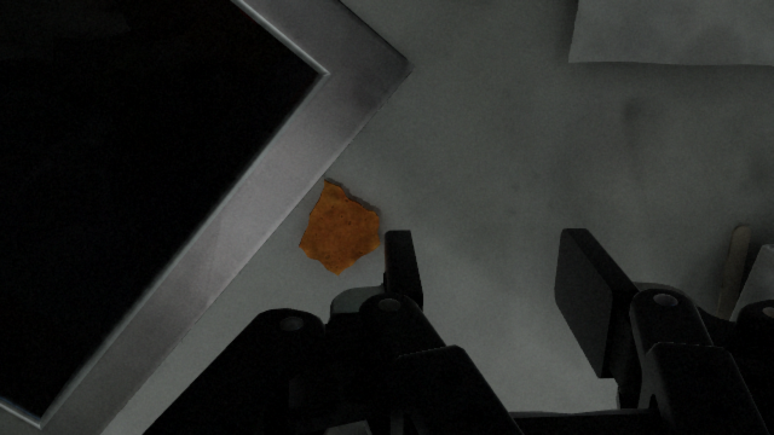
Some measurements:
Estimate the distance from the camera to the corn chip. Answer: 7.5 in
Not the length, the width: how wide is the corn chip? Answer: 0.9 in
